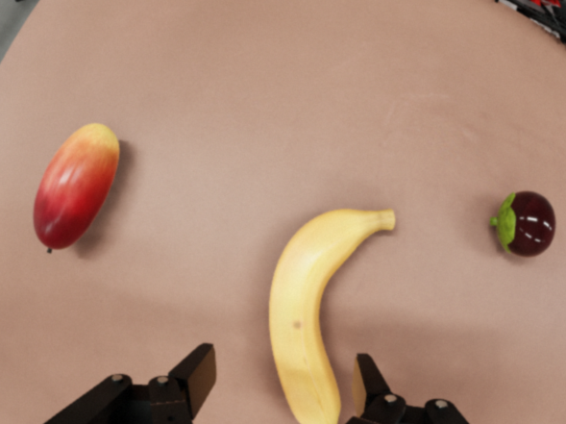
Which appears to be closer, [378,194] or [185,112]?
[378,194]

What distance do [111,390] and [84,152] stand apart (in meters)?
0.202

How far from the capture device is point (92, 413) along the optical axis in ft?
0.237

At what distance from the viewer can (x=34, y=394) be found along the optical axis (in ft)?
0.794

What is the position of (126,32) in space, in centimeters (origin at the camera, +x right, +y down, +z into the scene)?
(-20.0, -22.7, 30.6)

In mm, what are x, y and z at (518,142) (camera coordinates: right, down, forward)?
(250, -80, 254)

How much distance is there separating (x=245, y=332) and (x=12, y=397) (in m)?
0.368

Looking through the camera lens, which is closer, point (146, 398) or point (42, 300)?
point (146, 398)

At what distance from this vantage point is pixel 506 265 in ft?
0.771

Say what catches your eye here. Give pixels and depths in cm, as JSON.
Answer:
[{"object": "electronic components", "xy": [562, 9], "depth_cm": 26.0}, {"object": "red yellow mango", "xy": [67, 180], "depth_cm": 20.9}, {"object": "dark round fruit", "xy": [531, 231], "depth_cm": 18.5}, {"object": "yellow banana", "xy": [301, 362], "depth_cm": 19.9}]

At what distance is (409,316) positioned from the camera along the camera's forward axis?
9.26 inches

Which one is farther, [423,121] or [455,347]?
[423,121]

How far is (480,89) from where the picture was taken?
26.5 centimetres

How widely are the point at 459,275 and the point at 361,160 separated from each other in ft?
0.450

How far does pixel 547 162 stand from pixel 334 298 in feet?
0.930

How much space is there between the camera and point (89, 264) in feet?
0.856

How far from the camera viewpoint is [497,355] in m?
0.221

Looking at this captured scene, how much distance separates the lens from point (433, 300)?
0.236 metres
